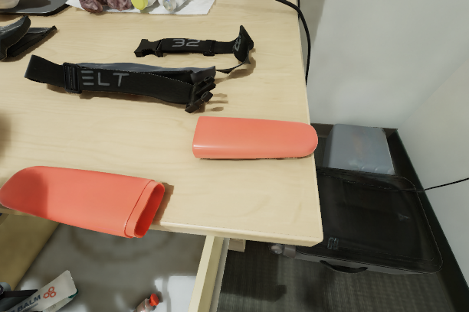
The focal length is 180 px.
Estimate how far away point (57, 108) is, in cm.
20.3
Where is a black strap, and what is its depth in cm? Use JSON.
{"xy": [93, 76], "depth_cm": 19.6}
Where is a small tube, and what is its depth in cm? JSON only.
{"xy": [43, 297], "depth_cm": 19.7}
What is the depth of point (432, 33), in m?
0.660
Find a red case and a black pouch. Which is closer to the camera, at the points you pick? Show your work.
Red case: at (68, 190), depth ≈ 13.0 cm
Black pouch: at (3, 38), depth ≈ 24.7 cm
Compare the depths: 13.0 < 24.7
Answer: red case
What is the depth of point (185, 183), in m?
0.151
